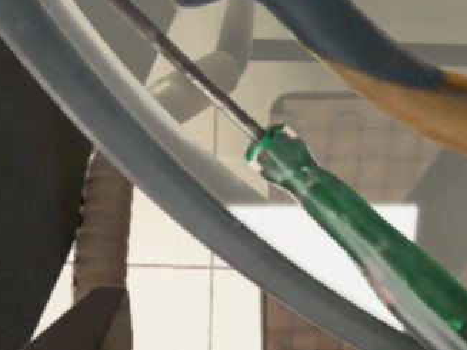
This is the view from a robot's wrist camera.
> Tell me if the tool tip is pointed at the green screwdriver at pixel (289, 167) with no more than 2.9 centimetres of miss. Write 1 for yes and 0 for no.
1
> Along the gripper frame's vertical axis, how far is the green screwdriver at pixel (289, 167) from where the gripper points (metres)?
Down 0.015 metres.
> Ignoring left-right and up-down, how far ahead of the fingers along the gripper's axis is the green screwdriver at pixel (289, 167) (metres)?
0.076 metres.
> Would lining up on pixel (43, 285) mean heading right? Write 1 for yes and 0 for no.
0
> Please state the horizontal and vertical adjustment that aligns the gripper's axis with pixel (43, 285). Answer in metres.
Left 0.122 metres and down 0.155 metres.
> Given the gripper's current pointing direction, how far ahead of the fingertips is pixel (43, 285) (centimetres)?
21.8 centimetres.
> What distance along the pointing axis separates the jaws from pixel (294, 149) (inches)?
3.1 inches.
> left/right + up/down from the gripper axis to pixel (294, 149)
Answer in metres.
Right 0.002 metres and down 0.011 metres.
